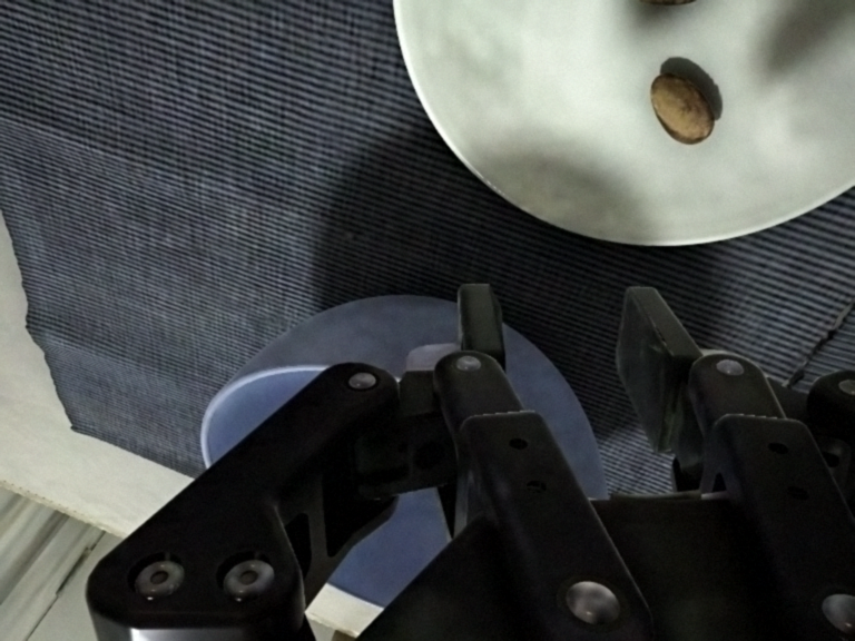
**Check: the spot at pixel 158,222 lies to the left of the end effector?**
yes

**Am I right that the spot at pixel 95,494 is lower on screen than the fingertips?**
Yes.

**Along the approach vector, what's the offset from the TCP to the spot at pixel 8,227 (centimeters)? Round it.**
About 16 cm along the axis.

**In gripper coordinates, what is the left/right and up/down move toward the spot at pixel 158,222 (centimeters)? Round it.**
In the gripper frame, pointing the fingers straight at the spot at pixel 158,222 calls for a shift of 14 cm to the left and 2 cm down.

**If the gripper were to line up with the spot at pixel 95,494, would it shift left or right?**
For the spot at pixel 95,494, it's left.

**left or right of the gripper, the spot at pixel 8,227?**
That's left.

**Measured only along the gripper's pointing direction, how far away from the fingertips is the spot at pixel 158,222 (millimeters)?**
132 mm along the approach axis.

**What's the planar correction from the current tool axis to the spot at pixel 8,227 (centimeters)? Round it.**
Shift 23 cm to the left and 3 cm down.

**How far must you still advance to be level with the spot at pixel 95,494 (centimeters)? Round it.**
25 cm more.

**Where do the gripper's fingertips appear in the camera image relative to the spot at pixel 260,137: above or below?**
The gripper's fingertips appear below the spot at pixel 260,137 in the camera image.

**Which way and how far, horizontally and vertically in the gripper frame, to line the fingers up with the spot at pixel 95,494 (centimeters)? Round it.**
To center the spot at pixel 95,494 on the tool axis, the gripper moves 27 cm to the left and 26 cm down.

